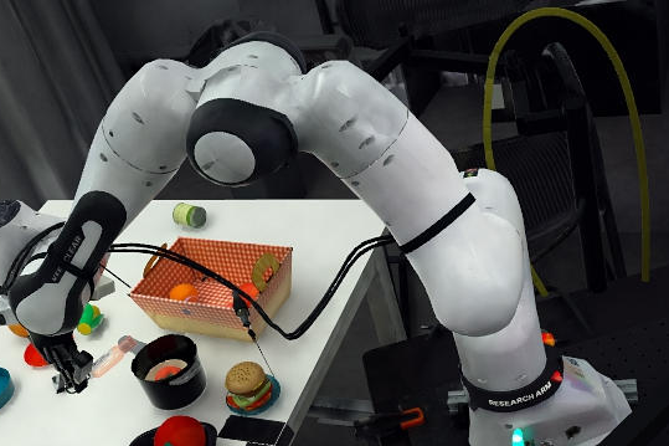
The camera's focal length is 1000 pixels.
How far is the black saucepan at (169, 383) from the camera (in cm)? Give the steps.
Real size: about 13.6 cm
Edge pixels: (164, 335), (173, 410)
Apparent size = sqrt((173 - 164)^2 + (410 - 335)^2) = 76 px
Distance from the camera = focal length * real size / apparent size = 1000 * 13.6 / 76 = 178.9 cm
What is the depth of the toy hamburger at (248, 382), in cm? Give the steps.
Real size: about 8.1 cm
Edge pixels: (248, 361), (248, 411)
Apparent size = 411 - 361 = 50 px
Distance from the camera = focal length * real size / apparent size = 1000 * 8.1 / 50 = 162.0 cm
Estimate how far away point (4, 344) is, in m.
2.003
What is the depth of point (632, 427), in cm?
91.9
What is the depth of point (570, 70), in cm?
243.4
